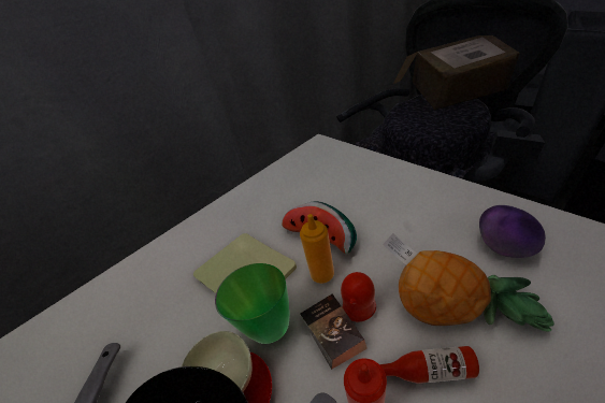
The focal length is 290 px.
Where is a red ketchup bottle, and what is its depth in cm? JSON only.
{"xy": [368, 377], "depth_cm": 22.5}
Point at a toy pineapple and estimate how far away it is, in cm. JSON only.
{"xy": [456, 289], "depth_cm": 30.9}
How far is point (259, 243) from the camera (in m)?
0.469
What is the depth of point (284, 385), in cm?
32.6
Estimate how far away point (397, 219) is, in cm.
49.2
